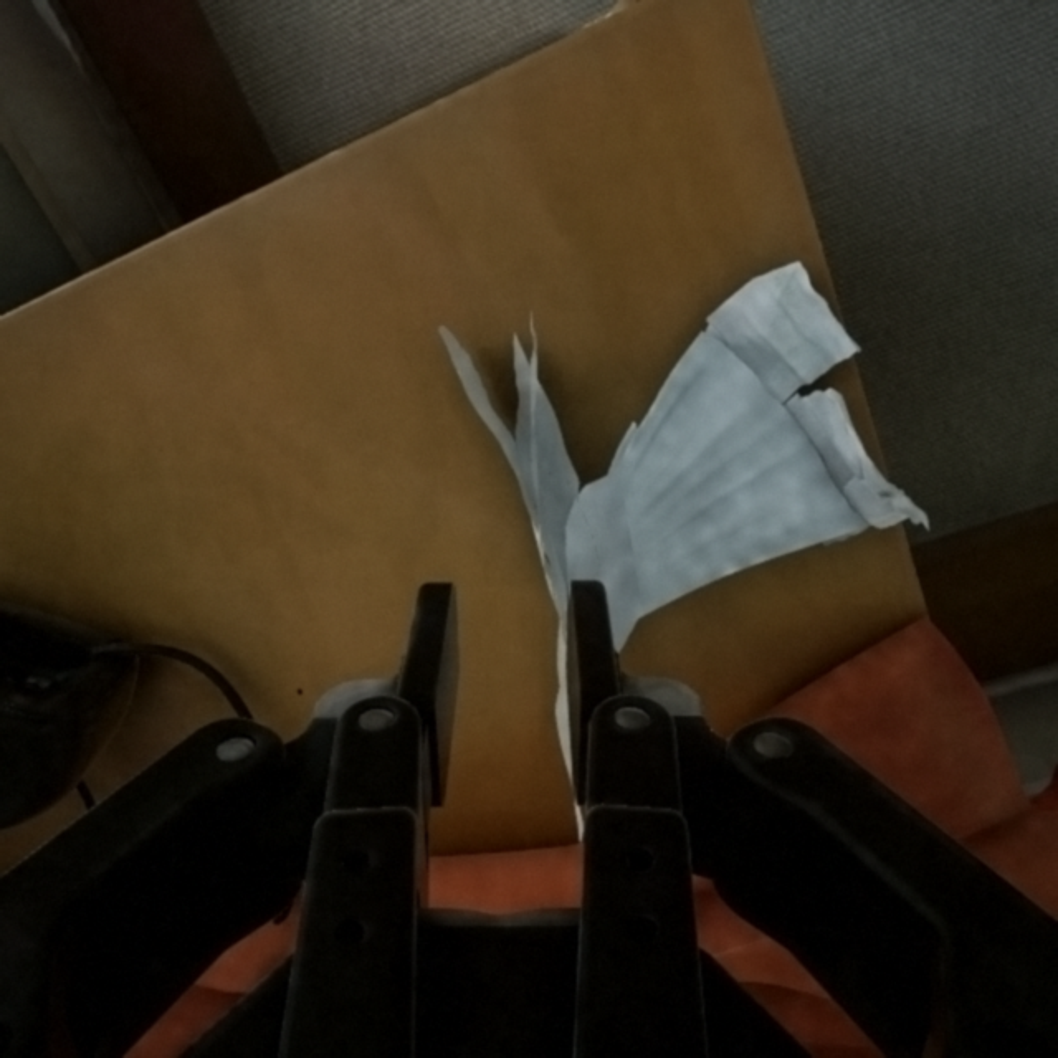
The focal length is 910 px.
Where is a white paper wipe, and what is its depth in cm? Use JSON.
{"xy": [724, 417], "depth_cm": 22.8}
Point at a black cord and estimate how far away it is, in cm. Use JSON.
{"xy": [235, 703], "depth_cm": 28.3}
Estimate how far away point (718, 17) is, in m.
0.211
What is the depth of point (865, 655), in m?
0.279
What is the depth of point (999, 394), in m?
1.006
